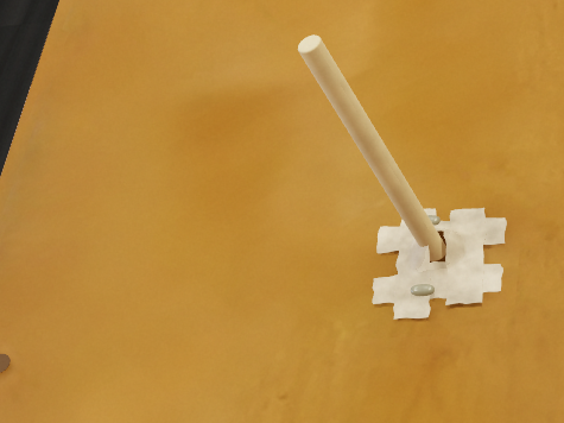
depth of the spot at pixel (378, 44)
(in cm) No need to be exact.
60 cm

distance from camera to the spot at pixel (422, 200) (cm)? No need to be exact.
54 cm

Checking: how far is the spot at pixel (50, 203) from my camera right now (cm)? No need to be exact.
59 cm

Can you tell if the spot at pixel (143, 281) is more than 90 cm away from the camera? True or false?
False

